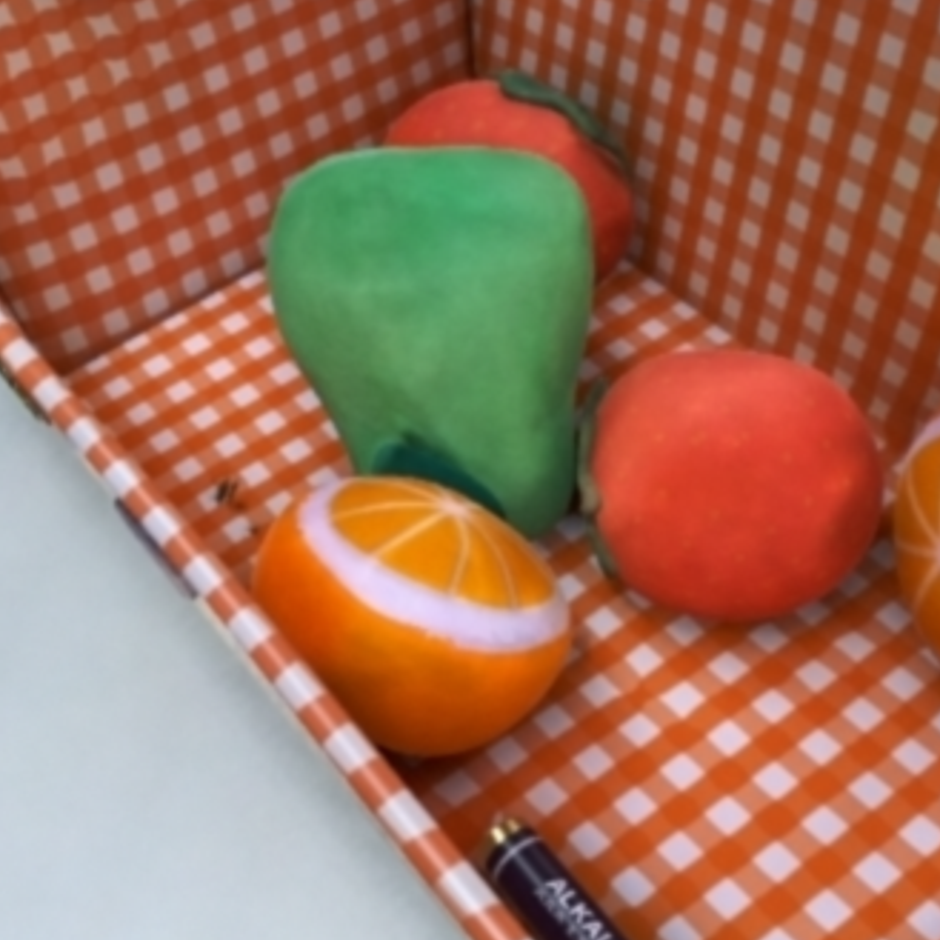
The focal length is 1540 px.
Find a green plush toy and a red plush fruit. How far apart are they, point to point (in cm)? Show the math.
Green plush toy: at (381, 272), depth ≈ 28.2 cm
Red plush fruit: at (775, 472), depth ≈ 26.3 cm
Offset across the image ≈ 7.5 cm
Depth offset = 28.2 − 26.3 = 1.9 cm
Distance = √(offset across the image² + depth offset²) = √(7.5² + 1.9²) = 7.7 cm
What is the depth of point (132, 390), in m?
0.347
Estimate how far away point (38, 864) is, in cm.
27.6
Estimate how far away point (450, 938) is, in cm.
25.9
